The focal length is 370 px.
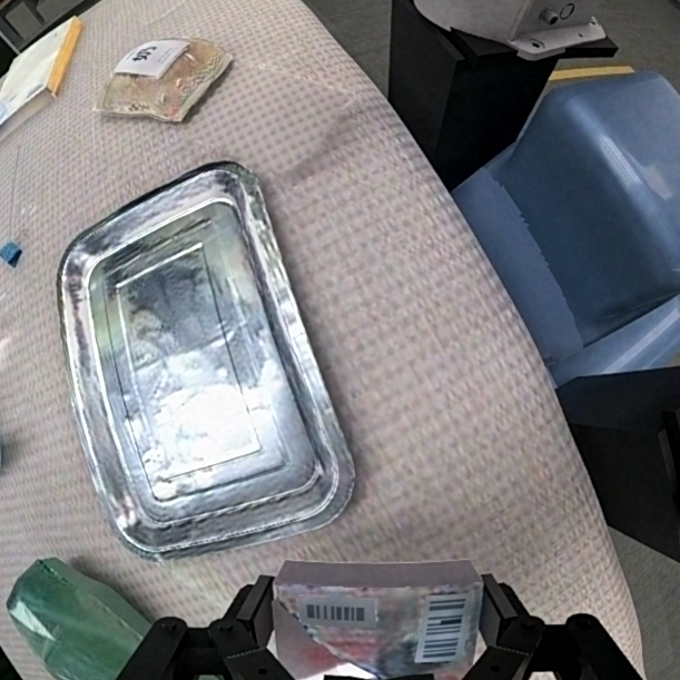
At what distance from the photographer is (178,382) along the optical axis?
0.234 meters

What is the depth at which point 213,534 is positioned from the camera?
0.669 feet

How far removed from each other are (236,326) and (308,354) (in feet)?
0.190

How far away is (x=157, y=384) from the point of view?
0.235 m

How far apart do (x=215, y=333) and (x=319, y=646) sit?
191 millimetres

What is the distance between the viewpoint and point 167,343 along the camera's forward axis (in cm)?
23.8

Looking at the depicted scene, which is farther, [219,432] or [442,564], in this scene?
[219,432]

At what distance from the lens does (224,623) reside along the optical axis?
0.093 meters

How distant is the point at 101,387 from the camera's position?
238 millimetres

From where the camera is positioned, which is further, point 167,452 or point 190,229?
point 190,229

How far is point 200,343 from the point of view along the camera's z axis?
9.29 inches

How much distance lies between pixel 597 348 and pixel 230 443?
2.023ft

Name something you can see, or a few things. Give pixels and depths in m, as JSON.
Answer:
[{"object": "cream book", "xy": [30, 91], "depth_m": 0.284}, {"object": "silver tray", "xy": [190, 446], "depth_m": 0.227}, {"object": "packaged pastry bag", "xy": [150, 89], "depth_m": 0.237}]

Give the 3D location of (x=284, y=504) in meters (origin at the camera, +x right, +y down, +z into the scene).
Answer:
(-0.036, 0.101, 0.211)

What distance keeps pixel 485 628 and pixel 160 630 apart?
11.7 cm

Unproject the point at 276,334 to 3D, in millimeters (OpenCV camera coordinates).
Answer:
(-40, -3, 228)

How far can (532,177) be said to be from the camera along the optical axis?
303mm

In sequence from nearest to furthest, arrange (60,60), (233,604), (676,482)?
(233,604) < (676,482) < (60,60)
